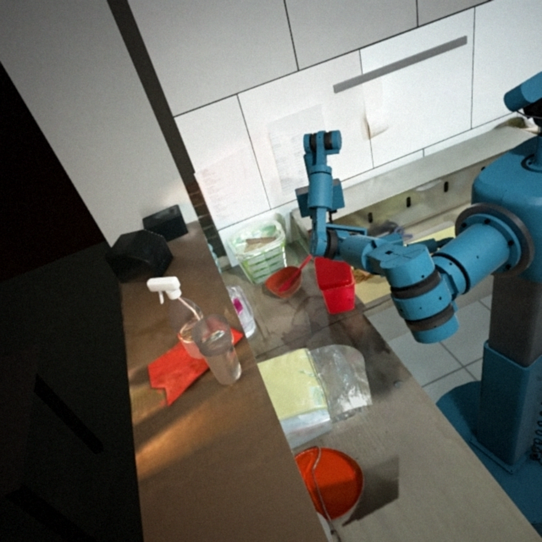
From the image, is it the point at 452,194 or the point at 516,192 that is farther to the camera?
the point at 452,194

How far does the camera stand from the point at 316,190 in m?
1.194

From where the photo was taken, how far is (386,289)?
153.2 cm

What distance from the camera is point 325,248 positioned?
117.6 cm

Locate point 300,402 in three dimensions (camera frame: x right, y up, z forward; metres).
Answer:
(0.080, -0.361, 1.201)

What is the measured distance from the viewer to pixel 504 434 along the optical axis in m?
1.466

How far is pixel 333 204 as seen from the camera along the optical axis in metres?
1.363

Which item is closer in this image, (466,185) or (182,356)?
(182,356)

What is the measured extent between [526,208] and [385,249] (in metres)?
0.277

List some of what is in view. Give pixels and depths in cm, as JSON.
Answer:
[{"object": "green tub", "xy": [275, 252], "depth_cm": 165.0}, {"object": "clear drinking glass", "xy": [208, 340], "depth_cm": 100.3}, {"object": "black box", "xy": [132, 262], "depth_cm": 139.4}, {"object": "red cloth", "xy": [178, 363], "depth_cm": 111.6}]

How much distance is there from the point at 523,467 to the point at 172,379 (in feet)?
4.259

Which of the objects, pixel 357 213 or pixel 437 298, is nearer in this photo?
pixel 437 298

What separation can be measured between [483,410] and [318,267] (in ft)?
2.440

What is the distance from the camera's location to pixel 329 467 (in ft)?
3.582

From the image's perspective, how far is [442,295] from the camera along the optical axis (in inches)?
32.42

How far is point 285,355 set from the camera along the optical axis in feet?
4.420

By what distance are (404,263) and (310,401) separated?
0.553 m

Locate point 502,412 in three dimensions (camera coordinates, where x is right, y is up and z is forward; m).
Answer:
(0.744, -0.453, 1.407)
